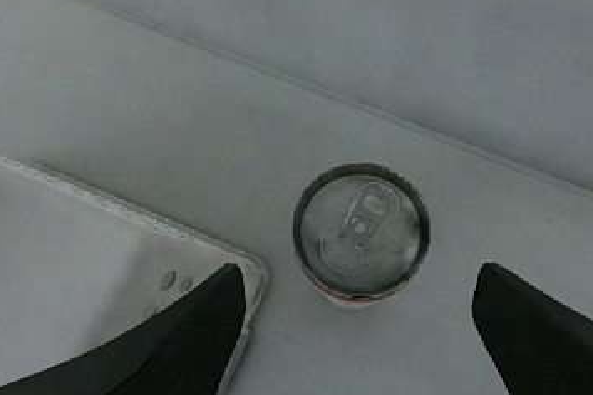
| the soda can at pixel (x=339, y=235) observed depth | 0.129 meters |
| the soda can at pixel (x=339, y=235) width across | 0.055 meters |
